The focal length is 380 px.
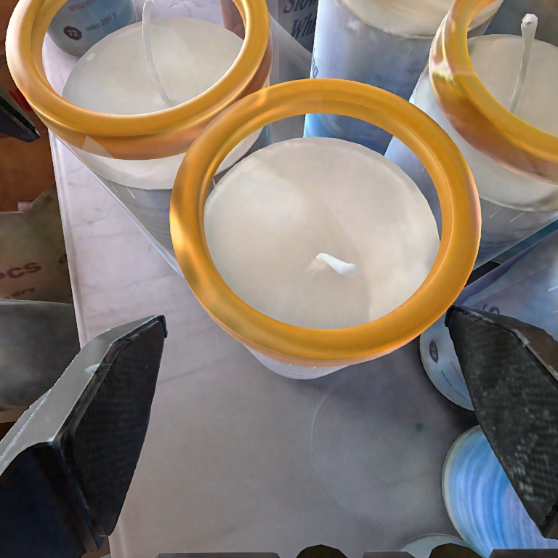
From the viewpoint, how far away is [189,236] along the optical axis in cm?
8.2

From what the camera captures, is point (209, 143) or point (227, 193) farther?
point (227, 193)

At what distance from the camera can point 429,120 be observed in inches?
3.52

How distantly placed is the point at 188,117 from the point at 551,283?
110 mm

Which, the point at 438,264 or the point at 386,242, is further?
the point at 386,242

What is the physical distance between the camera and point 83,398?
0.208 ft

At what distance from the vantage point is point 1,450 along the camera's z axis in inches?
2.40

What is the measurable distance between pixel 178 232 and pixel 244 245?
0.028m

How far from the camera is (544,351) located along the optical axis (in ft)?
0.235

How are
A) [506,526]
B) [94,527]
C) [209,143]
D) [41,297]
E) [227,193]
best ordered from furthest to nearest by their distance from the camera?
[41,297] > [506,526] > [227,193] > [209,143] > [94,527]

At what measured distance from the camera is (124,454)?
0.252ft

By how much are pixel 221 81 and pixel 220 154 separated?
0.019 meters

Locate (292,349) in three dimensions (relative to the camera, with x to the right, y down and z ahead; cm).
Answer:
(0.3, 1.4, 7.5)

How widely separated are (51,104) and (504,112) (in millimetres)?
109

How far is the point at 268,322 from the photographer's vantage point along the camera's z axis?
76mm

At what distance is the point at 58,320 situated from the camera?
354 millimetres

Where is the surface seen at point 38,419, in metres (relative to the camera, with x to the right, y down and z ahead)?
(-0.037, 0.022, 0.059)
